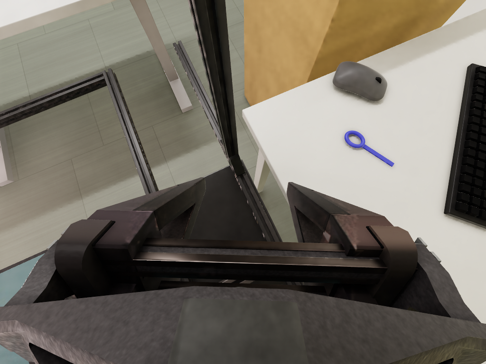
Give me the fingertip distance to the blue ring-ended strip.
[A] 22.6 inches [B] 35.7 inches [C] 14.3 inches
Answer:
C
Operator check: the spot at pixel x=377, y=121 left or right of TCP?
[A] left [B] right
Answer:
B
The gripper needs to line up with the mouse; what side-to-side move does that take?
[A] left 9.2 inches [B] right 9.2 inches
Answer:
B
